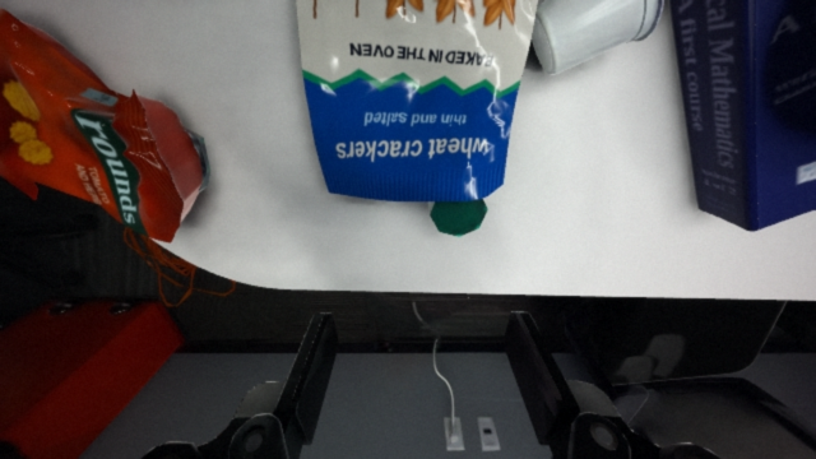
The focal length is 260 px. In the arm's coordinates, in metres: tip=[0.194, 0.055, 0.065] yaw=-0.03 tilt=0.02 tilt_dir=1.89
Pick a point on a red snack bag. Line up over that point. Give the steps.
Red snack bag: at (69, 121)
Spot straight below the gripper: (414, 201)
Offset right in the image ≈ -0.213 m
Offset up in the image ≈ 0.068 m
Image right, in the arm's axes = (cos(yaw), sin(yaw)) = (cos(-0.03), sin(-0.03)) = (1.000, -0.030)
Image up, in the arm's axes = (-sin(yaw), cos(yaw)) = (0.030, 1.000)
Move = offset right · image right + offset up · image up = -0.213 · (1.000, -0.030) + 0.068 · (0.030, 1.000) = (-0.211, 0.074) m
New position = tip + move = (0.194, 0.055) + (-0.211, 0.074) = (-0.017, 0.129) m
Length of the move = √((-0.211)² + 0.074²) = 0.224 m
Lined up to begin with (within 0.02 m)? 0.224 ≥ 0.02, so no
